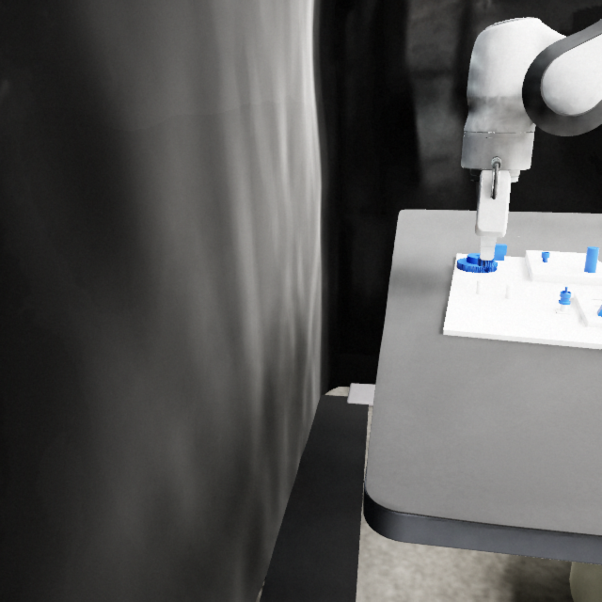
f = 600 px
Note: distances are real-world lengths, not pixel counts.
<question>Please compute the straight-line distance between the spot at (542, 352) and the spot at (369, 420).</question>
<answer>151cm.</answer>
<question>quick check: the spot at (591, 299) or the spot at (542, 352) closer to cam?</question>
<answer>The spot at (542, 352).</answer>
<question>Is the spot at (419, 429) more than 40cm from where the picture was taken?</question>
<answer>Yep.</answer>
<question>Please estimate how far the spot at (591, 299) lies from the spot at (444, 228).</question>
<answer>54cm.</answer>
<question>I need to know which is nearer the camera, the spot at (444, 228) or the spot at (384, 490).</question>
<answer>The spot at (384, 490).</answer>
